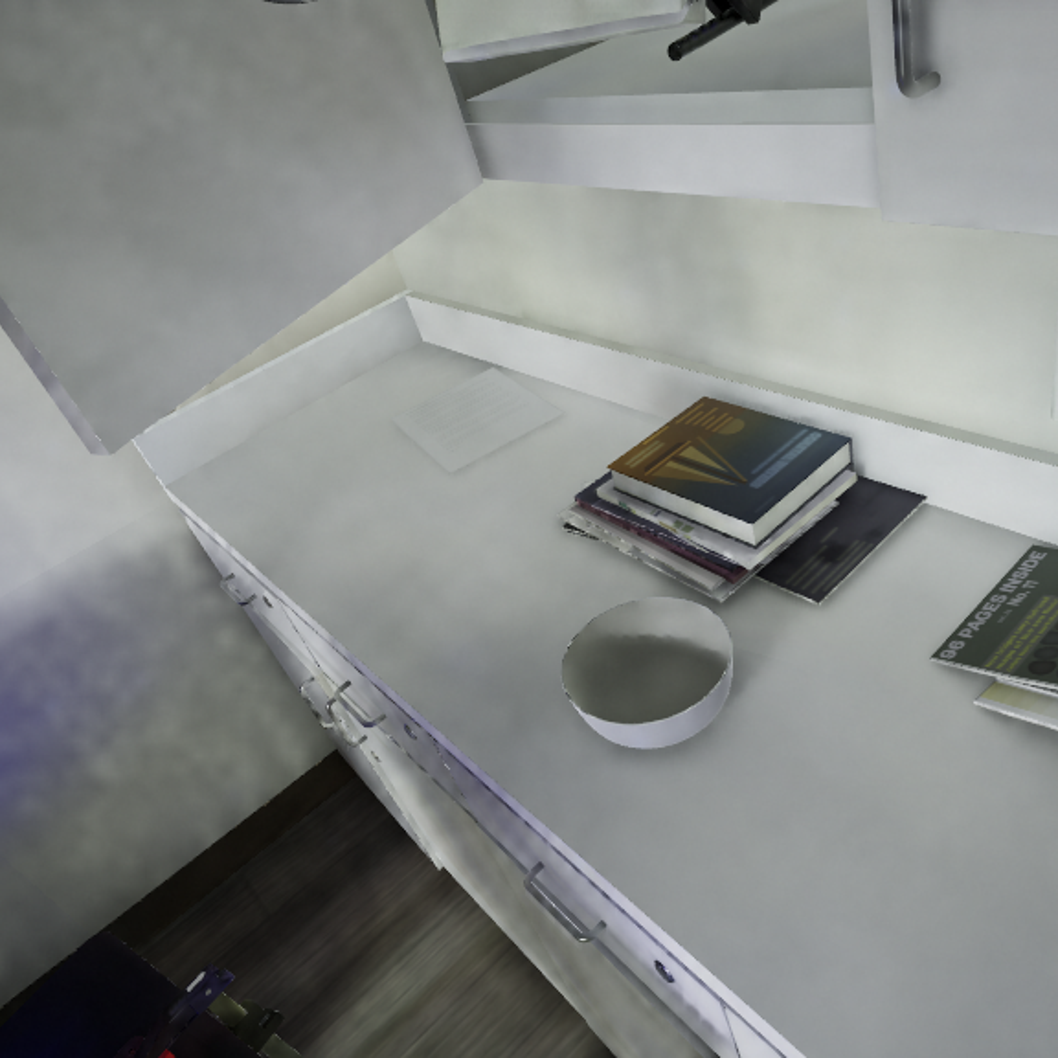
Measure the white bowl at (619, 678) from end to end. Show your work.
Physical size ≈ 17.4 cm
Opposite edges: (560, 672), (732, 672)
Apparent size = 732 - 560 = 172 px
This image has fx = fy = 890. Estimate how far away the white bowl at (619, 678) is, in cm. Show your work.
Distance = focal length · physical size / apparent size = 890 · 17.4 / 172 = 90.0 cm
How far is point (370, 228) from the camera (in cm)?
69.8
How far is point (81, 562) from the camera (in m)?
1.57
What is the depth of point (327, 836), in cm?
198.8
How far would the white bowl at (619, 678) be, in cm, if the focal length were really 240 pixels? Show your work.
Distance = focal length · physical size / apparent size = 240 · 17.4 / 172 = 24.3 cm
